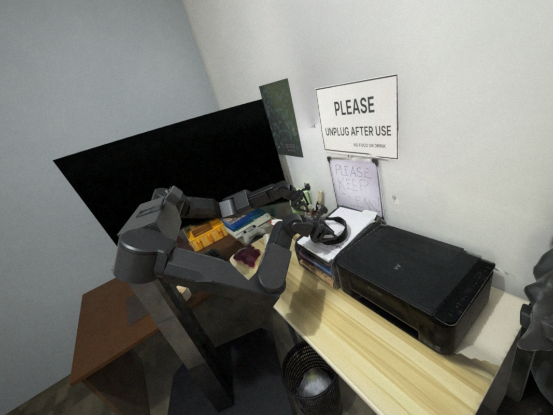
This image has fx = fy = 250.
**is the dark paper tray at [378, 218] closer than 2 m to the camera
Yes or no?**
yes

**Depth reading at the black mesh waste bin at [339, 408]?**
1.23 m

**I'm trying to tell which is farther from the camera, the spot at pixel [230, 389] or the black printer at [412, 276].**
the spot at pixel [230, 389]

**At what distance from the camera does the yellow drawer box at [193, 234] appear?**
1.75 m

**Give an estimate of the distance between the yellow drawer box at [193, 234] and the spot at pixel [244, 261].**
0.56 m

**please estimate depth for the spot at pixel [368, 245]**
0.98 m

